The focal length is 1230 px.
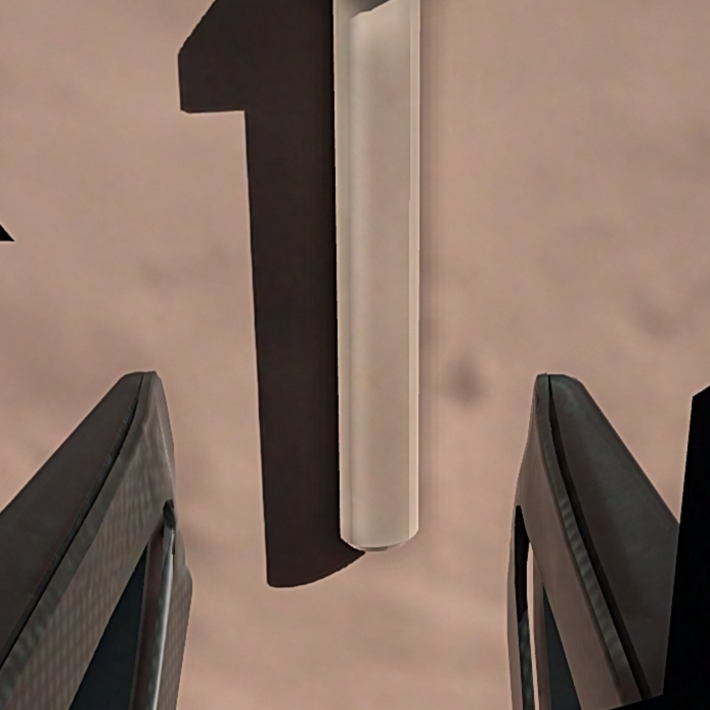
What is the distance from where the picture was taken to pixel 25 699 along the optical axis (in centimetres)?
7.5

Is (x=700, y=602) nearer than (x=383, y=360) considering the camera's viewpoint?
Yes

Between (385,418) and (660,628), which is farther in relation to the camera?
(385,418)

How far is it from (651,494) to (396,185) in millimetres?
63

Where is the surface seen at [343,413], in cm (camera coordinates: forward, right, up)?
(15.5, -0.1, -0.7)

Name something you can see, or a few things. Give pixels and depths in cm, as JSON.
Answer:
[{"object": "bolt", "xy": [368, 44], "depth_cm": 14.1}]

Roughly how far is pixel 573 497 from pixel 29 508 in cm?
4.1

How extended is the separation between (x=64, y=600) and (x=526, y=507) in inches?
1.63

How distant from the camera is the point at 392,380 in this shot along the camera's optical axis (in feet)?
0.497

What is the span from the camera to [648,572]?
84 mm

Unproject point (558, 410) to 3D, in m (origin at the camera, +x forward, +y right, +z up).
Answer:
(0.107, 0.018, -0.005)

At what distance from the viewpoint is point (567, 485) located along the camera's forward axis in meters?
0.096

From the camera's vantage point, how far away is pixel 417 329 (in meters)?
0.154

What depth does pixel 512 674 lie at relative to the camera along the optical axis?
11.3cm

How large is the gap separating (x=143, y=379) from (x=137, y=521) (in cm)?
1.6

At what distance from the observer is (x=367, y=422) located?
0.153m

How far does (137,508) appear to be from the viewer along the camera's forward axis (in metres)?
0.102
